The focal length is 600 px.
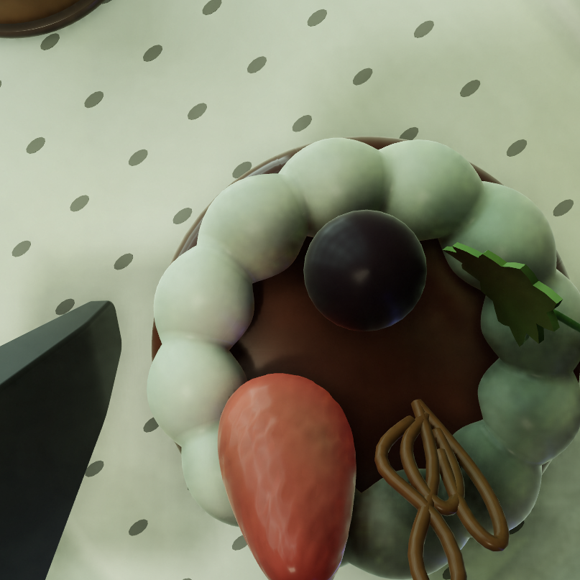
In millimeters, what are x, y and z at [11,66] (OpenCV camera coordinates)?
(-63, -50, 135)

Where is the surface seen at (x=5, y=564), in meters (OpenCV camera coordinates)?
(-0.036, 0.035, 0.075)

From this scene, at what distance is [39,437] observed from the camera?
82 mm

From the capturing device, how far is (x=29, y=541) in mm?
81

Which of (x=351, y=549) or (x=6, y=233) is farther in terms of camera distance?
(x=6, y=233)

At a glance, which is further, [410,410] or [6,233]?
[6,233]

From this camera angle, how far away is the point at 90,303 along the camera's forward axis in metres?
0.11

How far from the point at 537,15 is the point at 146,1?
0.281 feet

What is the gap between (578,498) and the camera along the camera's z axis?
5.24 inches

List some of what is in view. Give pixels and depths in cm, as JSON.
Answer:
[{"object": "cream cake", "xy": [309, 290], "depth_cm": 7.0}]

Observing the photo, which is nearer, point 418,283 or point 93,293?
point 418,283

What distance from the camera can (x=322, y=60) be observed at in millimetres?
134

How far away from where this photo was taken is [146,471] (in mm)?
134

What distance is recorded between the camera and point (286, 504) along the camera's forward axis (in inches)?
2.37

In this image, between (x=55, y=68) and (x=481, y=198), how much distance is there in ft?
0.34

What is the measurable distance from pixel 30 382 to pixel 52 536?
0.02 metres

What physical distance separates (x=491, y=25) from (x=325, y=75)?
3.7cm

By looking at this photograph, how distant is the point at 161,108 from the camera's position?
0.440 feet
